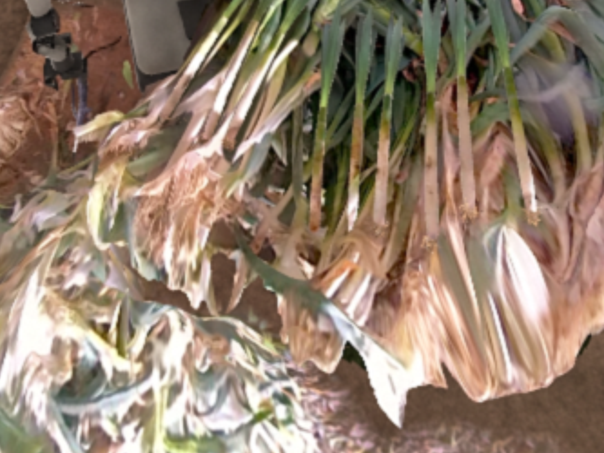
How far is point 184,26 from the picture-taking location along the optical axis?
3.747 ft

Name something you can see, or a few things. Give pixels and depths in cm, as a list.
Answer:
- green onion (242,109): 86.7 cm

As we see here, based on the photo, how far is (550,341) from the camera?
2.319ft

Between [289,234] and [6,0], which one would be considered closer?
[289,234]

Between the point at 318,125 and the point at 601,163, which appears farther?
the point at 318,125

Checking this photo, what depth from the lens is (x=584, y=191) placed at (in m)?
0.683

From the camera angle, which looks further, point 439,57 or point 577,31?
point 439,57

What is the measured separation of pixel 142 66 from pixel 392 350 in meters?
0.904

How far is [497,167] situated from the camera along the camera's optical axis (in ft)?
2.358

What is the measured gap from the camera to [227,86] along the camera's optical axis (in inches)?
34.75

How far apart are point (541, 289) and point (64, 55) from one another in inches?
44.60

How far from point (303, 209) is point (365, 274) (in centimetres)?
20.1

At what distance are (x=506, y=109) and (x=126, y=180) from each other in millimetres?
697

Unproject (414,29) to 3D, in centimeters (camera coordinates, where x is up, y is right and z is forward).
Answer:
(41.4, 24.1, 94.0)

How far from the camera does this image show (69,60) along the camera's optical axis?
1051mm

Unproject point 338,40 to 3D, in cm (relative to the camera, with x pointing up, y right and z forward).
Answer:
(38.5, 7.6, 94.3)

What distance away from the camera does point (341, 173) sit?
91.2 cm

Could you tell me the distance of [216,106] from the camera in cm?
87.9
